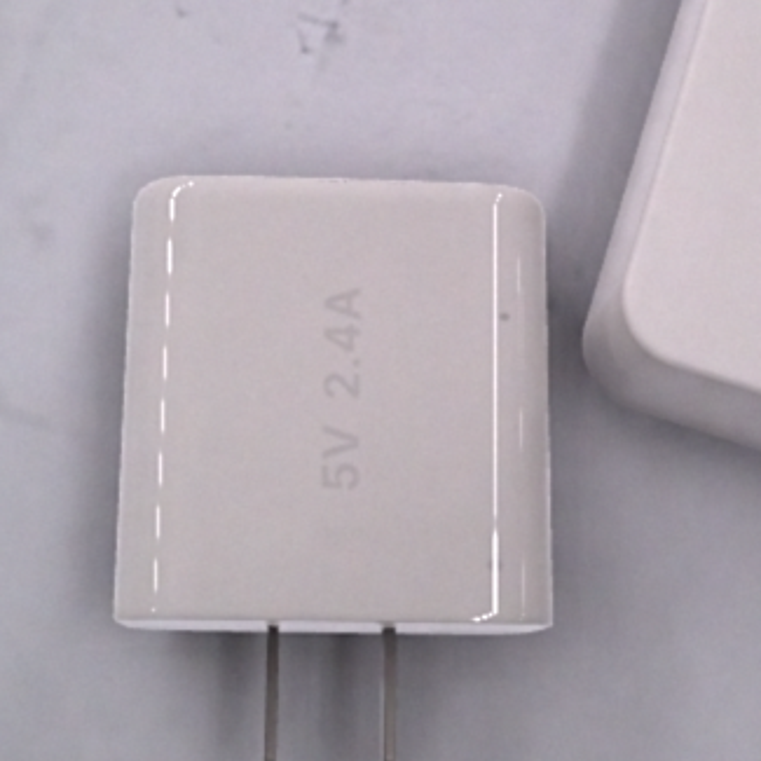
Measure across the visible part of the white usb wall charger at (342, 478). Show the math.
Real span ~ 4.7 cm
Endpoints: (119, 474), (549, 483)
Span in the image = sqrt((549 - 119)**2 + (483 - 474)**2) = 430 px
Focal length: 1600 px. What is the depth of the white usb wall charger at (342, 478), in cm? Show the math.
Depth = focal length * real span / span in the image = 1600 * 4.7 / 430 = 17.5 cm
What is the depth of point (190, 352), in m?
0.17
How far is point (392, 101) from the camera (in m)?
0.21
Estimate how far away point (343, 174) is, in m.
0.21
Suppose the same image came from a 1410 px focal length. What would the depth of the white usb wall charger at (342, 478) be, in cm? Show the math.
Depth = focal length * real span / span in the image = 1410 * 4.7 / 430 = 15.4 cm
